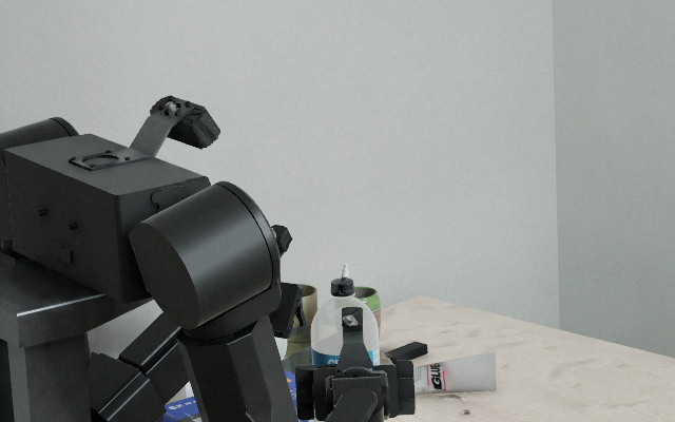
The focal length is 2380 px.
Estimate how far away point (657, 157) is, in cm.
374.8
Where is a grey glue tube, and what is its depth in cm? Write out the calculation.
Pixel: (469, 370)
Opposite edges: (454, 358), (455, 392)
Apparent size = √((455 − 454)² + (392 − 358)²) = 34 px
Real size ≈ 4.8 cm
Depth = focal length × real size ÷ apparent size = 2380 × 4.8 ÷ 34 = 336.0 cm
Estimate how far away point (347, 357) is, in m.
2.924
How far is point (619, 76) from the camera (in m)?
3.763
